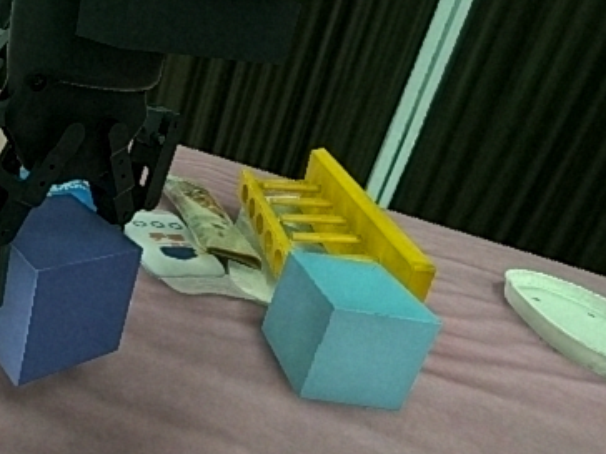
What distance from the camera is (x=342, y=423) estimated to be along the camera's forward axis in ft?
1.202

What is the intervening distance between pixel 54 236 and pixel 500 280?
57.4 cm

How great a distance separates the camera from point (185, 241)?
48.7 centimetres

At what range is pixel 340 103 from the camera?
1.190m

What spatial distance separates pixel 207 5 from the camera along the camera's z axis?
0.552 ft

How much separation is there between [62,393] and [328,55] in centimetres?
98.4

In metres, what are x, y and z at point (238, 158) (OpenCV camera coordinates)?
(-0.153, -0.153, 1.160)

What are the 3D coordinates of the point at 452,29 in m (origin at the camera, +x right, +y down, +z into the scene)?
(0.258, -0.403, 1.174)

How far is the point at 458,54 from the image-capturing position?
3.893 ft

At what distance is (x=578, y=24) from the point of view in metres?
1.092

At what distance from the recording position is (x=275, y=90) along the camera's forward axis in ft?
3.682

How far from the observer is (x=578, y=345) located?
573mm

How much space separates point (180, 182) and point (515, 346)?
1.096 ft
